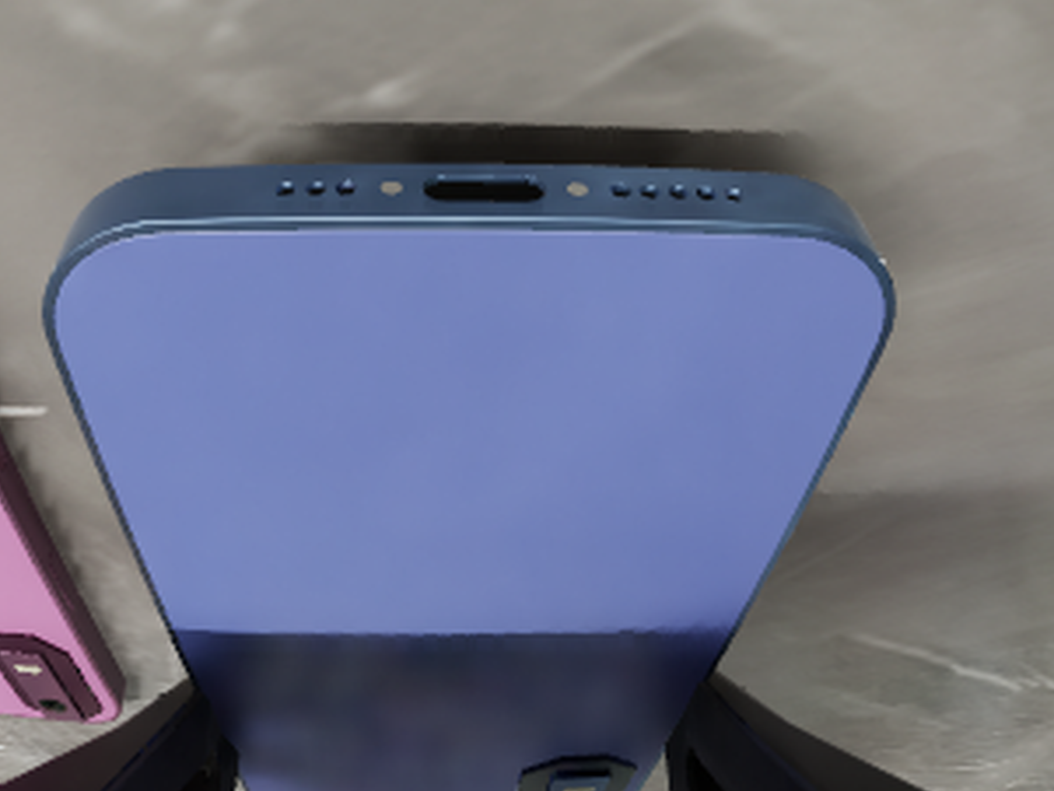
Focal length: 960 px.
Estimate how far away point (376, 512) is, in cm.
9.4
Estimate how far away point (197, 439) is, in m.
0.085
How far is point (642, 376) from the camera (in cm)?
8.0
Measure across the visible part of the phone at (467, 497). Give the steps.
Actual size ≈ 7.1 cm
Endpoints: (109, 497), (808, 497)
Size in the image = 808 - 109 = 699 px
